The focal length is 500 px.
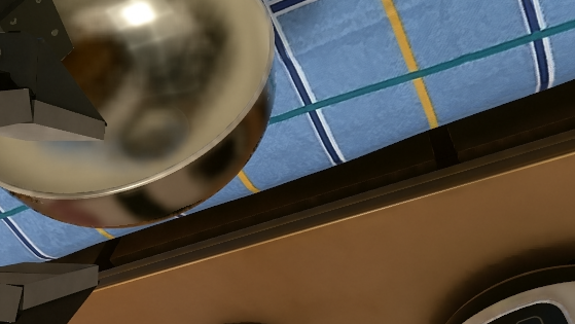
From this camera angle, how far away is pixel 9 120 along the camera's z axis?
114 millimetres

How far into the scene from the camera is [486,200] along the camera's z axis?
0.363 metres

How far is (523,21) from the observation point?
0.336m

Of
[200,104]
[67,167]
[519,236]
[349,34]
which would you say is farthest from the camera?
[519,236]

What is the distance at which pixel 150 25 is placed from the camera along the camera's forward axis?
0.250m

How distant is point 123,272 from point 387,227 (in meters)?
0.247

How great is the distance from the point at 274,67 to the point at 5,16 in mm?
108

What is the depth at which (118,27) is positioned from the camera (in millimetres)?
248

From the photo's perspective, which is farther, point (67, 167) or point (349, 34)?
point (349, 34)

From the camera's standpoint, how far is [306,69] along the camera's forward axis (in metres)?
0.369

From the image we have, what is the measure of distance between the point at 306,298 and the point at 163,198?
11.44 inches

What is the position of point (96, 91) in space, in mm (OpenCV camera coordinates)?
(-95, -35, 246)

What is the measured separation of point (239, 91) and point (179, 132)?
0.036 m

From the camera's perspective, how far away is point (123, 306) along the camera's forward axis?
1.524ft

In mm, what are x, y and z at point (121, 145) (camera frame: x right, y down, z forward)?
(-79, -8, 236)

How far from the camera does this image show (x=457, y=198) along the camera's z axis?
364 millimetres

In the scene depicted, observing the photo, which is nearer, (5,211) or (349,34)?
(349,34)

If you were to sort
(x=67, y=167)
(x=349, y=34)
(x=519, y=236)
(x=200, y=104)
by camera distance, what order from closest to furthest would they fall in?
1. (x=67, y=167)
2. (x=200, y=104)
3. (x=349, y=34)
4. (x=519, y=236)

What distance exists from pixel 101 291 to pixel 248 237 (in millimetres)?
154

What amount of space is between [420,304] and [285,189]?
6.06 inches

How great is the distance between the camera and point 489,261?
394 mm

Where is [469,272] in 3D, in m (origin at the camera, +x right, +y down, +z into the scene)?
(0.145, 0.088, 0.402)

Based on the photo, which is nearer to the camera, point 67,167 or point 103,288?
point 67,167
